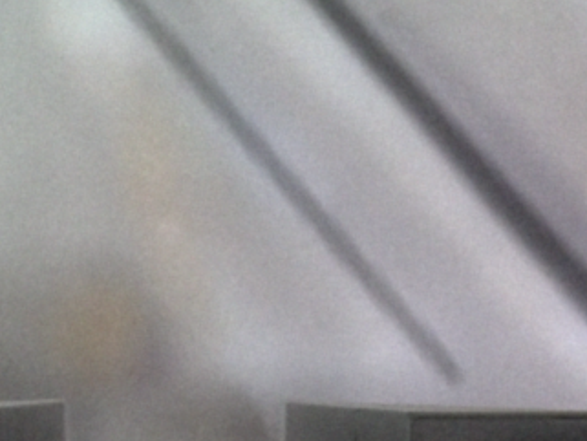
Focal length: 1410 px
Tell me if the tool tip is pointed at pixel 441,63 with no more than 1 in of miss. nope
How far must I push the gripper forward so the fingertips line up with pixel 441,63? 24 mm
